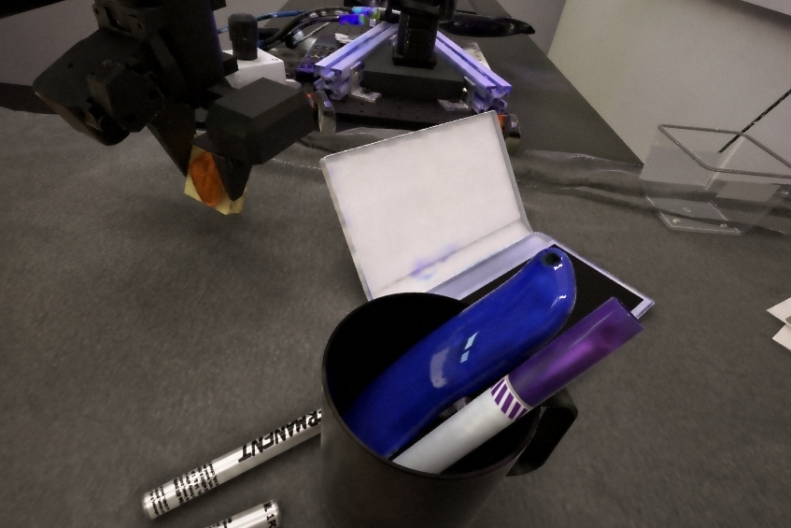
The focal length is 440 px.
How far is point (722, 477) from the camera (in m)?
0.257
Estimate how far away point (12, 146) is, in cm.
46.0
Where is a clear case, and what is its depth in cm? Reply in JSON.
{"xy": [713, 190], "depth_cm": 41.4}
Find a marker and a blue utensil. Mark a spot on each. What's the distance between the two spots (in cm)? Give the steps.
Marker: pixel (248, 452), depth ≈ 22.8 cm
Blue utensil: pixel (525, 301), depth ≈ 17.0 cm
Difference in the image plane ≈ 14.9 cm
Depth difference = 22.8 - 17.0 = 5.8 cm
Distance = sqrt(difference in the image plane^2 + depth difference^2) = sqrt(14.9^2 + 5.8^2) = 16.0 cm
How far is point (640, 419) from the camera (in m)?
0.282
